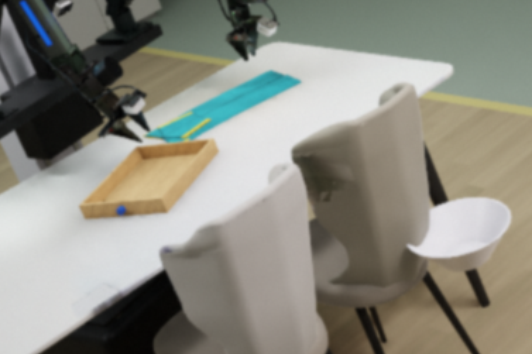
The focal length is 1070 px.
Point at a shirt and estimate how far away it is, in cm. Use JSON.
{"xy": [172, 133], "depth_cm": 283.6}
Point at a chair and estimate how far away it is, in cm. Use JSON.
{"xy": [277, 337], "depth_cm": 222.8}
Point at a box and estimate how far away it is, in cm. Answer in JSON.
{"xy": [170, 174], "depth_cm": 263.2}
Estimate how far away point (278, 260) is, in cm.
214.7
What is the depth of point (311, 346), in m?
2.366
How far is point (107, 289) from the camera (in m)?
2.211
